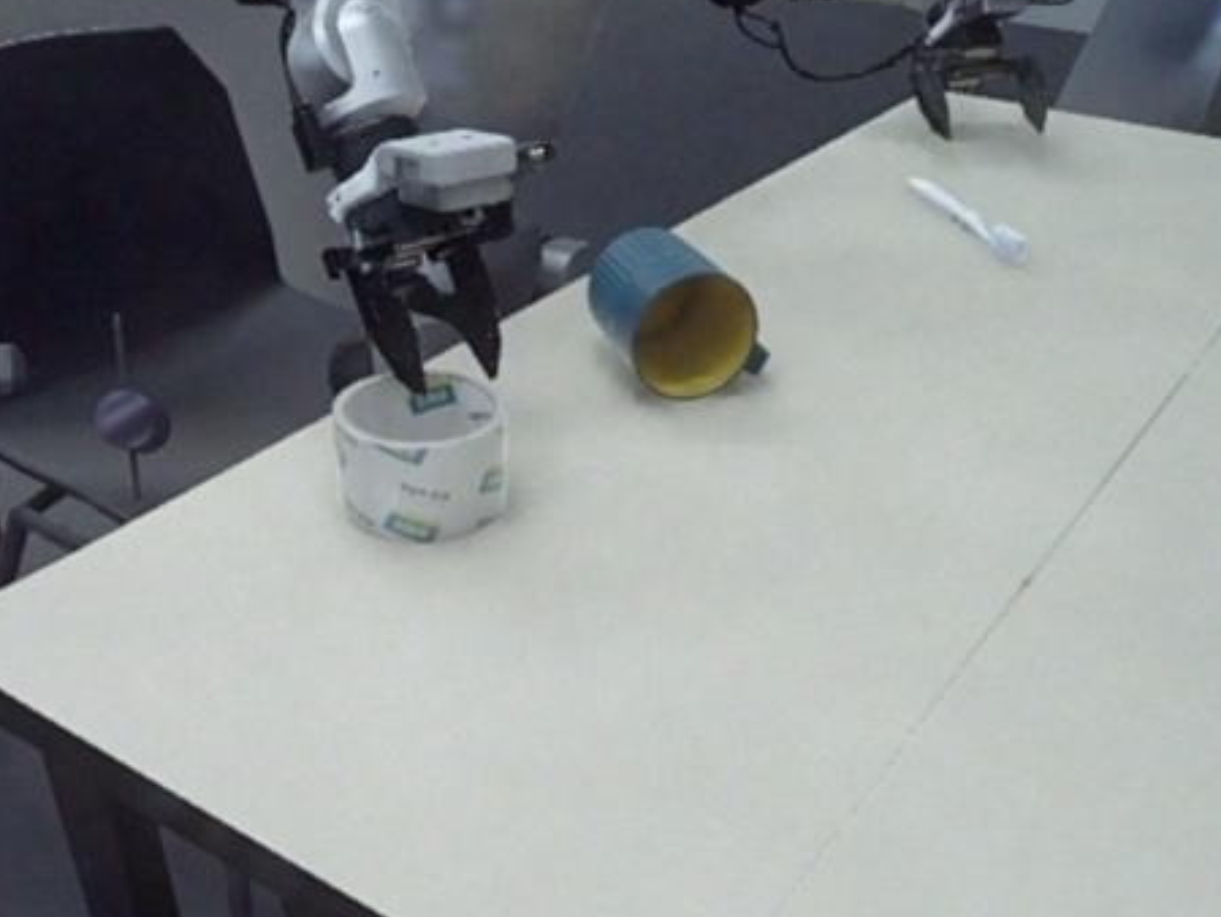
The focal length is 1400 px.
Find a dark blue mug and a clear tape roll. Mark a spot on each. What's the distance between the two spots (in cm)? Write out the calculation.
Dark blue mug: pixel (712, 337), depth ~ 88.4 cm
Clear tape roll: pixel (383, 454), depth ~ 68.9 cm
Offset in the image plane ~ 21.1 cm
Depth offset = 88.4 - 68.9 = 19.5 cm
Distance = sqrt(offset in the image plane**2 + depth offset**2) = sqrt(21.1**2 + 19.5**2) = 28.7 cm
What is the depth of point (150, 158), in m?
1.643
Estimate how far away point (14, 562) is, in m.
1.504
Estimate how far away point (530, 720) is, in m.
0.600
